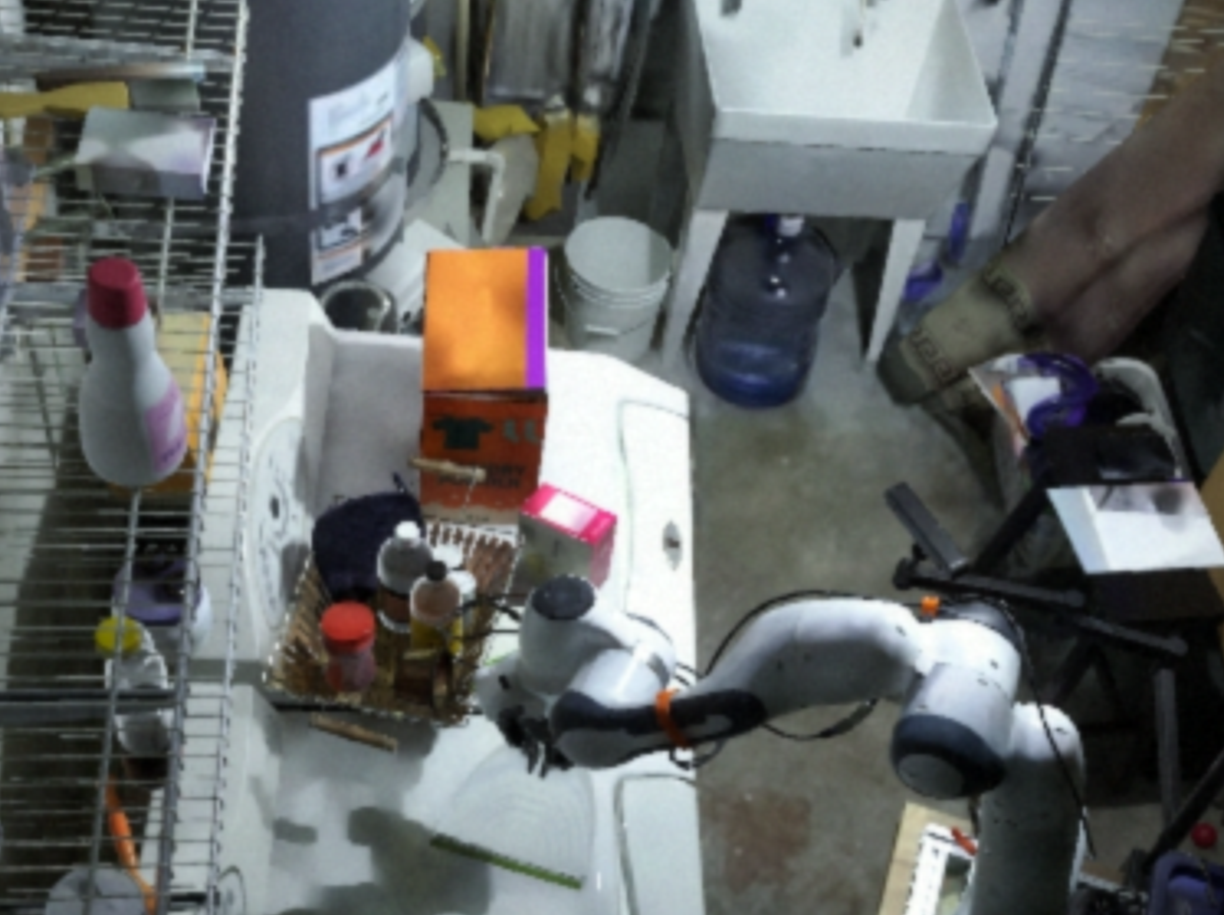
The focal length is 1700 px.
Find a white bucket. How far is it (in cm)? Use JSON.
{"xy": [618, 329], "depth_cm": 386.8}
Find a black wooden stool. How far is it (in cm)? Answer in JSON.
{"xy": [1071, 464], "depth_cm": 316.8}
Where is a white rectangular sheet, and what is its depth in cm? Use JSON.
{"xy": [1104, 542], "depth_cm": 306.0}
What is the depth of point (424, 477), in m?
2.364
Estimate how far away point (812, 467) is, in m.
3.920
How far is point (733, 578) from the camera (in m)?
3.674
